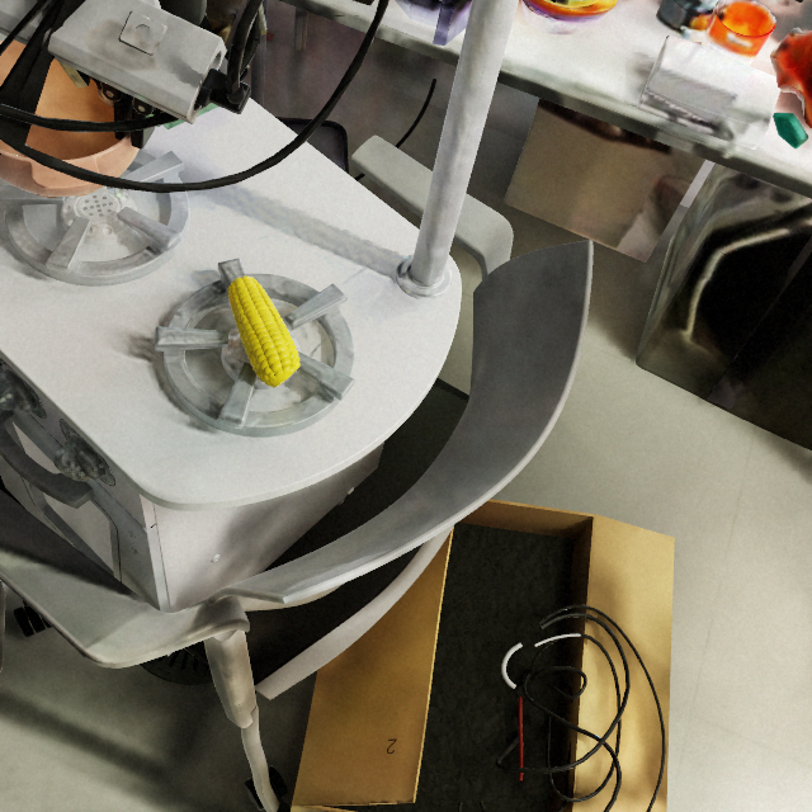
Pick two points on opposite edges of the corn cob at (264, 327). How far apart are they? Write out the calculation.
Real span ≈ 3.0 cm
Edges: (241, 340), (282, 319)
Apparent span = √((282 − 241)² + (340 − 319)²) = 46 px
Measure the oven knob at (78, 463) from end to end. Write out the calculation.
Real span ≈ 3.1 cm
Edges: (63, 447), (94, 479)
Apparent span = √((94 − 63)² + (479 − 447)²) = 45 px
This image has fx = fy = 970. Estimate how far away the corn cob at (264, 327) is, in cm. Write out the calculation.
Depth = focal length × real span / apparent span = 970 × 3.0 / 46 = 63.3 cm
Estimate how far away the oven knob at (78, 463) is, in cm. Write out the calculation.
Depth = focal length × real span / apparent span = 970 × 3.1 / 45 = 66.8 cm
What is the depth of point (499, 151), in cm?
208.5
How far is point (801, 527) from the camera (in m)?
1.722
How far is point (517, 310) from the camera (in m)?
0.961
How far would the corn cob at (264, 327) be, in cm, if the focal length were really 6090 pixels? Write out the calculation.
Depth = focal length × real span / apparent span = 6090 × 3.0 / 46 = 397.2 cm
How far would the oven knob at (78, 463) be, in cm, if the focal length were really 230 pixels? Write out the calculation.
Depth = focal length × real span / apparent span = 230 × 3.1 / 45 = 15.8 cm
